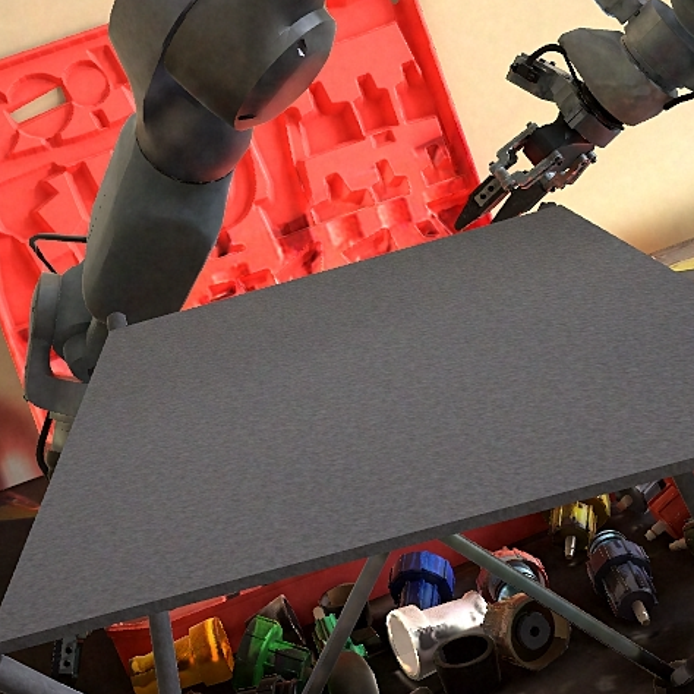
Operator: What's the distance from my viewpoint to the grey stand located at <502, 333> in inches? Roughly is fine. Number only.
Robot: 29
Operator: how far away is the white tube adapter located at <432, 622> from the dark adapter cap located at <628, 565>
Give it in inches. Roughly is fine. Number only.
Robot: 6
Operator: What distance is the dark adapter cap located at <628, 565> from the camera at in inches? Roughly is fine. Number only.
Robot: 47
